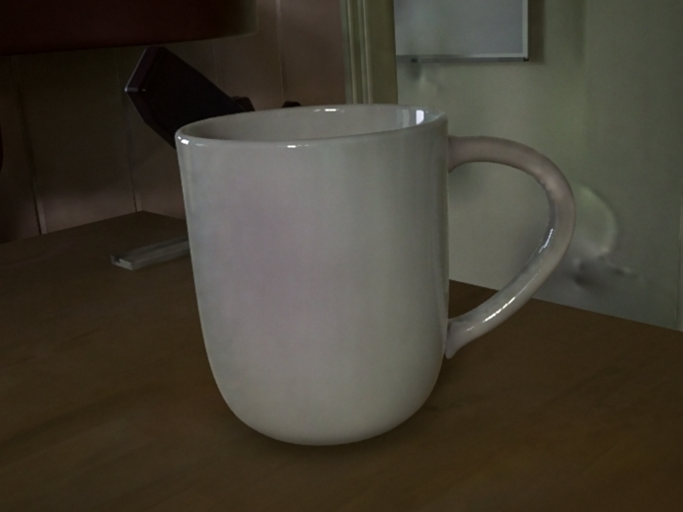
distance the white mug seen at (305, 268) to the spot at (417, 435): 7.1 cm
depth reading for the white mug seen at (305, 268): 22.1 cm
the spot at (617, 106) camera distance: 157.2 cm
